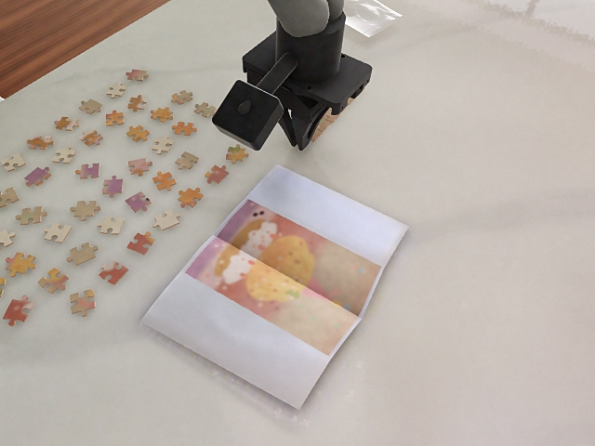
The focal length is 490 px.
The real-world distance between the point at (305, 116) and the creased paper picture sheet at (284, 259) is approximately 5 in.
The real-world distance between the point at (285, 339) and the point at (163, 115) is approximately 11 in.
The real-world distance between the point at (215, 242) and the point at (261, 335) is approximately 4 in.
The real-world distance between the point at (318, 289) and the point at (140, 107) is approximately 11 in.
